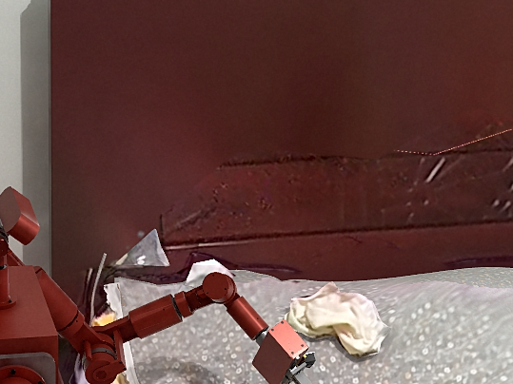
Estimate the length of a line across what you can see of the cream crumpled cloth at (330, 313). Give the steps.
Real span ≈ 20.2 cm
Edges: (295, 297), (384, 338)
Apparent span = sqrt((384 - 295)^2 + (338 - 297)^2) = 98 px
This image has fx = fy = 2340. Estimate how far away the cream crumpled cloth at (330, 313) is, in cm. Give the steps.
Distance from the camera = focal length * real span / apparent span = 2340 * 20.2 / 98 = 482.3 cm
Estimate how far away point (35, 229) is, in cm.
387.1
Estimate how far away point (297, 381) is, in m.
4.498
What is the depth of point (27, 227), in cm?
386.2
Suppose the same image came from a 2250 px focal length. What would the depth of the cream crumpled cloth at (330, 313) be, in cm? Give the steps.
Distance from the camera = focal length * real span / apparent span = 2250 * 20.2 / 98 = 463.8 cm
